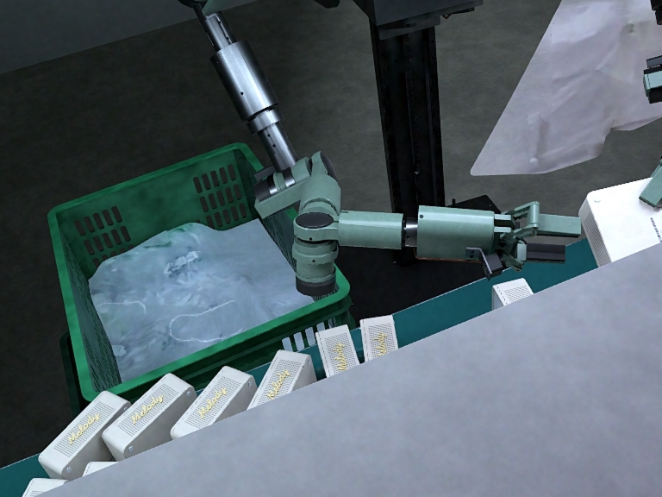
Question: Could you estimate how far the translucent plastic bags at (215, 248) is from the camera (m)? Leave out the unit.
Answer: 1.69

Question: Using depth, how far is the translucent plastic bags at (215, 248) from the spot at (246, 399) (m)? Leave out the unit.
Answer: 0.69

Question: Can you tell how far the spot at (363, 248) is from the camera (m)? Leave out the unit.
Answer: 1.99

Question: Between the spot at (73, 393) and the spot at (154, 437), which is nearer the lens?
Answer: spot at (154, 437)

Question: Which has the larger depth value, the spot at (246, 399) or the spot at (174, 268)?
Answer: spot at (174, 268)

